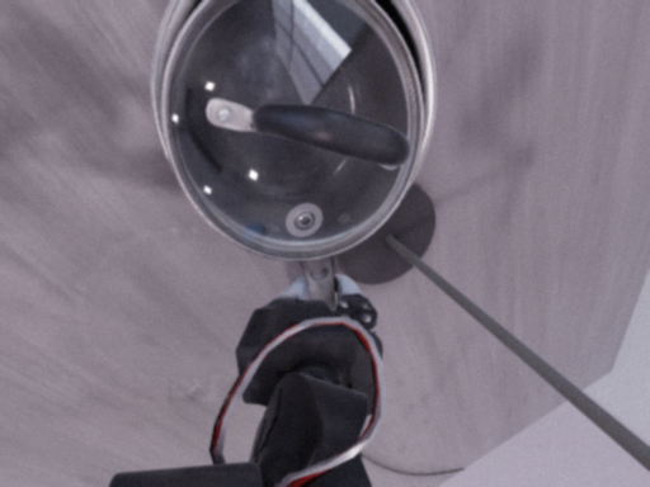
The spot at <333, 444> sits 7.3 cm from the camera.
Measured from the camera, the spot at <321, 285> is 20.0 cm away.
The spot at <301, 395> and the glass lid seen at <281, 129> are 9.0 cm apart.
Of the glass lid seen at <281, 129> and the spot at <490, 440>, the camera is closer to the glass lid seen at <281, 129>.
The z-distance from the camera to the spot at <3, 24> is 15.5 cm.
From the lens, the spot at <301, 395> is about 8.8 cm away.
As for the spot at <588, 143> and the spot at <10, 56>, the farther away is the spot at <588, 143>.
A string stretched from the spot at <10, 56> to the spot at <588, 143> would measure 54.7 cm.
